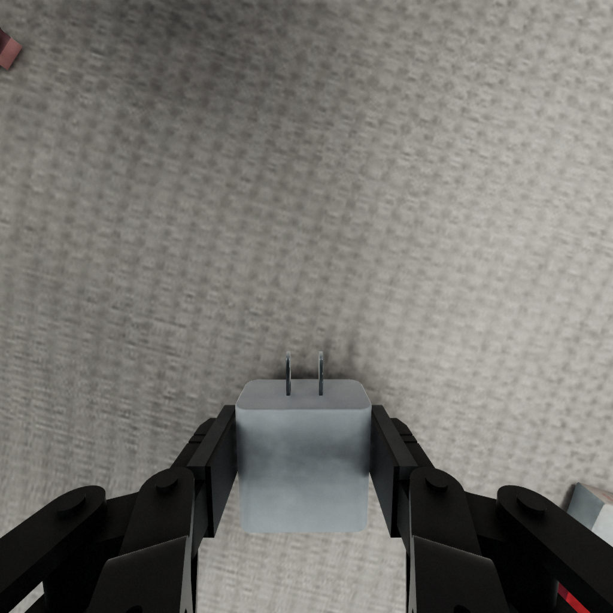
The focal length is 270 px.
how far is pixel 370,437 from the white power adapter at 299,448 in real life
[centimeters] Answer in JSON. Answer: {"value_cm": 2.6}
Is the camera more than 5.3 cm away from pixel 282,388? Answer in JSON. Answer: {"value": true}
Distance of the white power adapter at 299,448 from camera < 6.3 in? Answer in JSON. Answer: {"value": true}
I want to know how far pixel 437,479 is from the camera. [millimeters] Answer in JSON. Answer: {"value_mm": 64}
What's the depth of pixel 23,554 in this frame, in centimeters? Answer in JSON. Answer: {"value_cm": 4.9}
